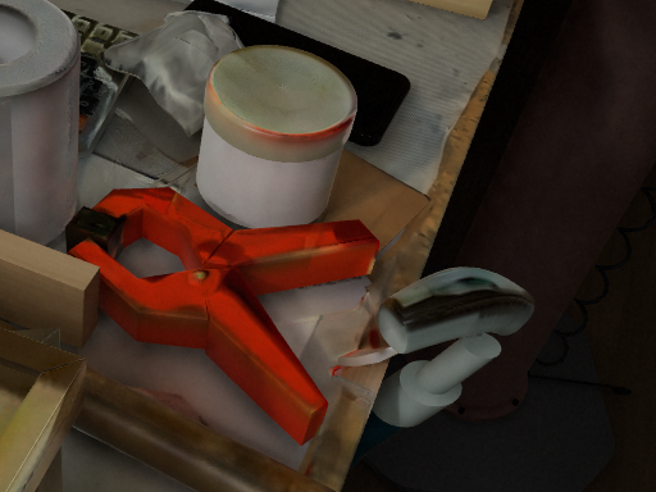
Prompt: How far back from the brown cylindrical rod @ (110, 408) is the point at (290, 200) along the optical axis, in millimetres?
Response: 98 mm

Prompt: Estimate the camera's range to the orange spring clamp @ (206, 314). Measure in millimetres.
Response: 400 mm

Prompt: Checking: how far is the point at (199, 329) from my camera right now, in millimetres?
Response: 401 mm

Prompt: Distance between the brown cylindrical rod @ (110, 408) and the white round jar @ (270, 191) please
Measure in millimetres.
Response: 141 mm

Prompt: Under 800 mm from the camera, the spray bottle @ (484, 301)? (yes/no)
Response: Yes

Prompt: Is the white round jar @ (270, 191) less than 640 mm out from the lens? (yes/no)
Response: Yes

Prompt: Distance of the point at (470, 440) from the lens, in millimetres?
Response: 1476 mm

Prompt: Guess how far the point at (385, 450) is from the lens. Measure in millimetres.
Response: 1428 mm

